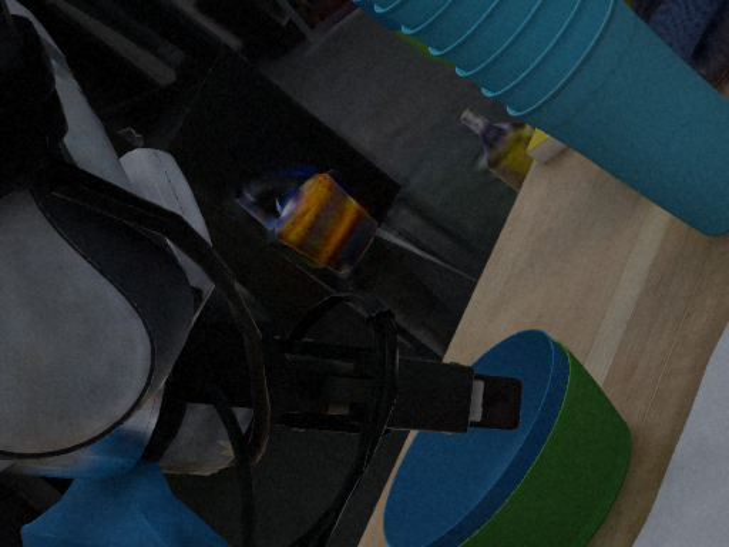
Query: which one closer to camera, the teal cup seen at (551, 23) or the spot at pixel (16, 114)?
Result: the spot at pixel (16, 114)
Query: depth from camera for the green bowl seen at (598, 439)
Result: 975mm
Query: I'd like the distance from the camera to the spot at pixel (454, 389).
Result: 875mm
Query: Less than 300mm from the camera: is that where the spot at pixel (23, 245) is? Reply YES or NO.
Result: NO
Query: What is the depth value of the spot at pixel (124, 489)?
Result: 837mm
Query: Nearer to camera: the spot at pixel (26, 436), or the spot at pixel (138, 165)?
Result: the spot at pixel (26, 436)
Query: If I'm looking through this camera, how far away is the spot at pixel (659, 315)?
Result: 1061mm
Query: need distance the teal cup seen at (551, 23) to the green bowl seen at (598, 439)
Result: 185mm
